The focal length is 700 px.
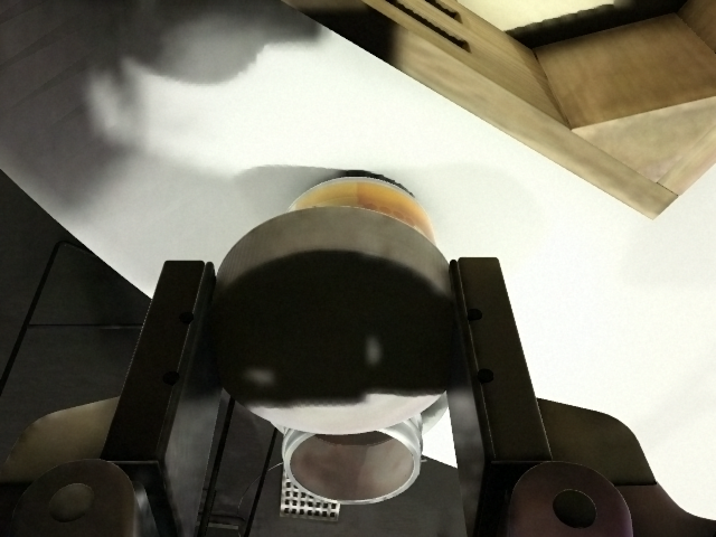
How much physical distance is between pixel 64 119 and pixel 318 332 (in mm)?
157

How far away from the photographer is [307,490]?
183mm

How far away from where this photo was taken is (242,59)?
20.9cm

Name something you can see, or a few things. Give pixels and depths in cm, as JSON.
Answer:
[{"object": "white cap", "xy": [379, 308], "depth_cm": 10.1}]

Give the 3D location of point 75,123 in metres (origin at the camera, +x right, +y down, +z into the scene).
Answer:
(-0.090, -0.046, 0.223)

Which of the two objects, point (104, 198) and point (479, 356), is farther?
point (104, 198)

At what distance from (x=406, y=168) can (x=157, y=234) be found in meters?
0.092

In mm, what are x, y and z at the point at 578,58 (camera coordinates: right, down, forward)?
(60, -57, 191)

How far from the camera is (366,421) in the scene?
11.7cm

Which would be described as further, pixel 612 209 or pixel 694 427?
pixel 694 427

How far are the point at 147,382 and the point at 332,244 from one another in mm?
30

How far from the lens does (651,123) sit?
0.164m

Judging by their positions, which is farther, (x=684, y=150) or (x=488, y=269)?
(x=684, y=150)

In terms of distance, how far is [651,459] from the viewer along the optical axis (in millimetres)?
332

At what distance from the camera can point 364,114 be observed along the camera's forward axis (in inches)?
8.68

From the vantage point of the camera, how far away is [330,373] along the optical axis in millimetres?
110

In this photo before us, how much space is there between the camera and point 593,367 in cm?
29.3

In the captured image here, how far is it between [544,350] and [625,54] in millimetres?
136
